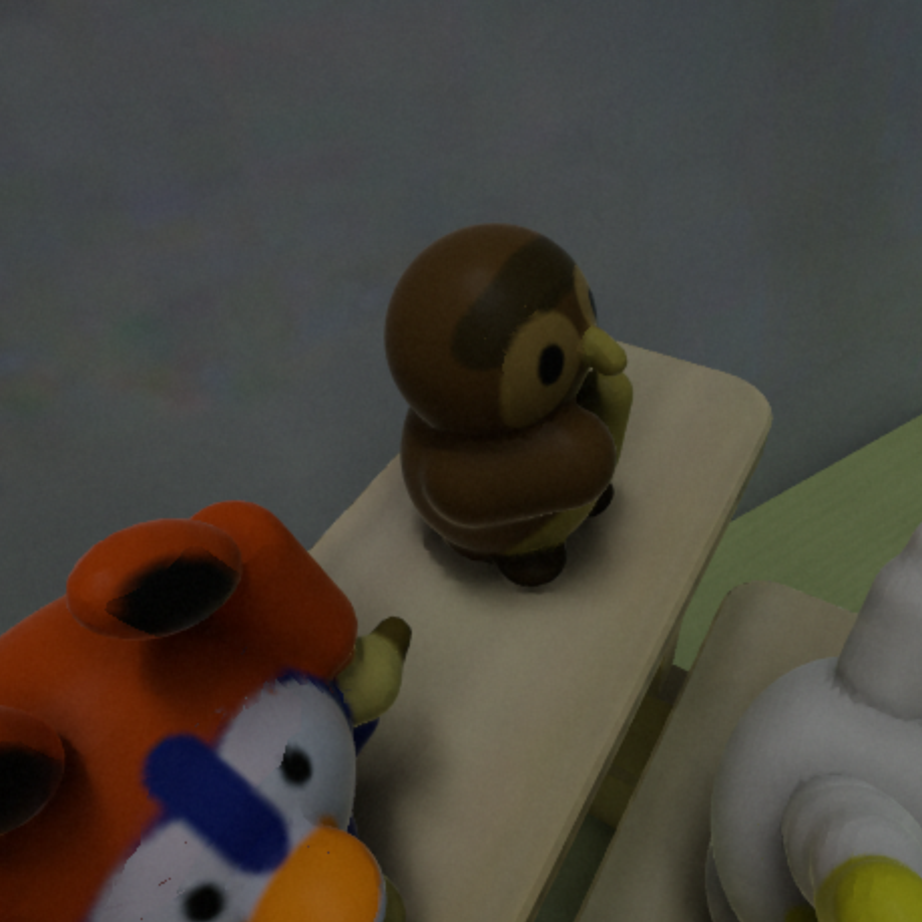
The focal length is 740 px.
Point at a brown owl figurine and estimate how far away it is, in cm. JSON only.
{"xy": [479, 450], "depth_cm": 8.6}
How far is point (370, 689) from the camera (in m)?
0.064
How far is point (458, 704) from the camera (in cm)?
9.1
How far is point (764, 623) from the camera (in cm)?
15.3
